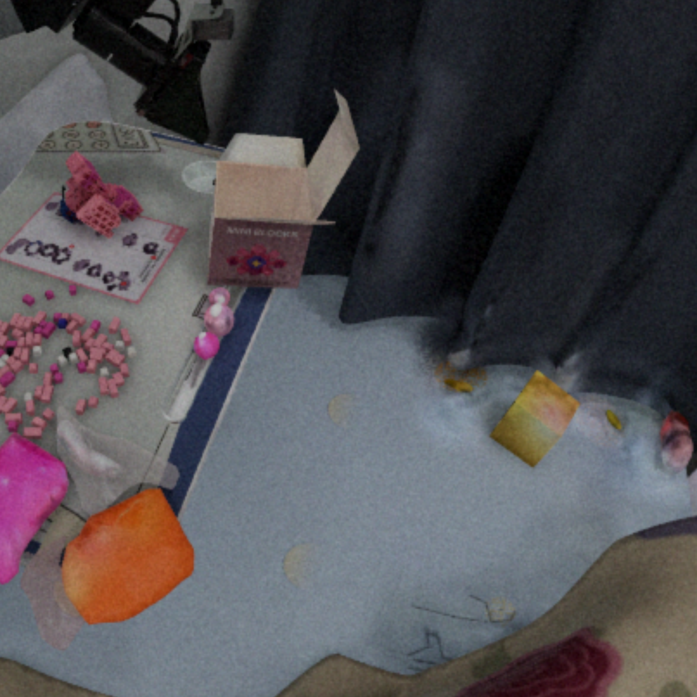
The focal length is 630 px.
- the translucent whitish bag at [106, 462] z-depth: 0.497 metres
- the spot at pixel [353, 668] depth: 0.687 metres
- farther-by the spot at pixel [606, 204] vs the orange bag at [109, 562]: 0.357 metres
- range to the open cardboard box at [281, 204]: 0.730 metres
